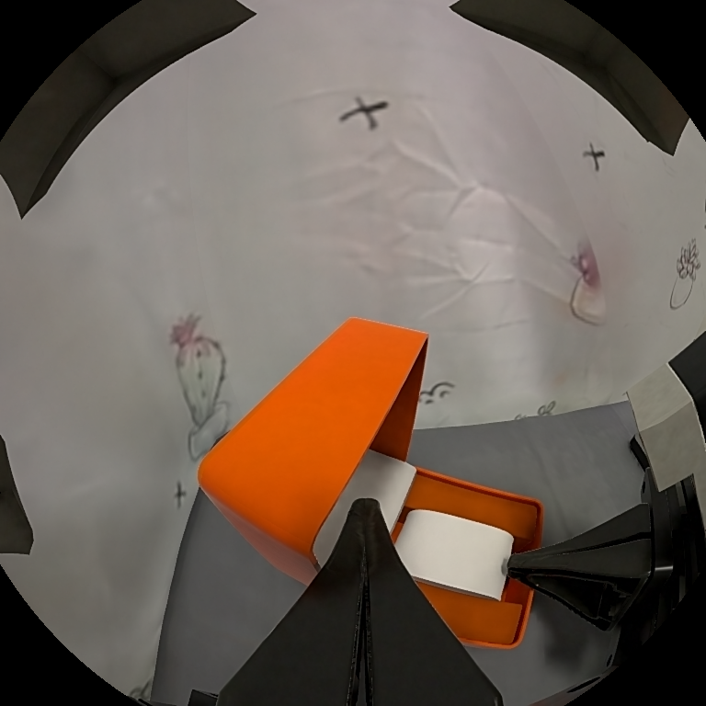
Tell me if the spot at pixel (208, 100) is beyond 5 cm from the camera. Answer in JSON. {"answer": true}
Is the spot at pixel (353, 381) more in the foreground than the spot at pixel (544, 477)? Answer in JSON. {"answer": true}
Is the camera more than 8.4 cm away from the spot at pixel (579, 449)? Answer in JSON. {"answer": true}
Give me the range from the camera to the spot at pixel (540, 455). (Unit: centimeters) Answer in JSON. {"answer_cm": 21.0}
